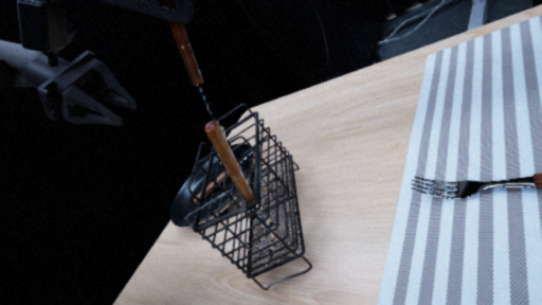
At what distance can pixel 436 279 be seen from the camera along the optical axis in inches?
11.58

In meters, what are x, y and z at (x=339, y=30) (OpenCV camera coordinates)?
(0.361, -0.647, 1.738)

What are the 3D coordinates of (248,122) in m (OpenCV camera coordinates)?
(-0.059, -0.078, 0.846)

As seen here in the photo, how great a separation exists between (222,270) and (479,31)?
54.6 centimetres

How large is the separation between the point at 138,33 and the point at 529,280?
165.9cm

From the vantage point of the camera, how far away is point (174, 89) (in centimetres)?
165.6

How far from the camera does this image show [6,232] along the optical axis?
1.128 m

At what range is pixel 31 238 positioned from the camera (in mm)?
1176

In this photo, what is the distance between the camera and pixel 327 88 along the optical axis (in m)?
0.707

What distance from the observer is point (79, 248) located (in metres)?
1.282

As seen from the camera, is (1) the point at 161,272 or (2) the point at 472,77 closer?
(2) the point at 472,77

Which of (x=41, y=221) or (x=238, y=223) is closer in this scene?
(x=238, y=223)

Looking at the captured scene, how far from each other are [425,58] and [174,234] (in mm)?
567

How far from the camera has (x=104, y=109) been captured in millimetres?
470

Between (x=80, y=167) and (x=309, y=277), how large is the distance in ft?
4.078

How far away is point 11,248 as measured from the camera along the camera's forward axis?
112.7 cm

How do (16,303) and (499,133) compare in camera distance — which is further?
(16,303)
